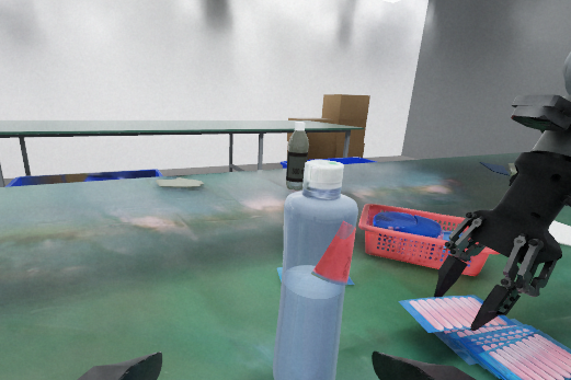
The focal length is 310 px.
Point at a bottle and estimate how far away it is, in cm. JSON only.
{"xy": [297, 168], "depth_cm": 98.8}
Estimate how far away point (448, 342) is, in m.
0.386
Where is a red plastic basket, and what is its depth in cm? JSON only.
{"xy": [374, 233], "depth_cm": 58.1}
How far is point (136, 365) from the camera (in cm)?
10.0
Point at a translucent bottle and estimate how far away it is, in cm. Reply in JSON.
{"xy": [303, 295], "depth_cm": 26.8}
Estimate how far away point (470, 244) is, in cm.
40.5
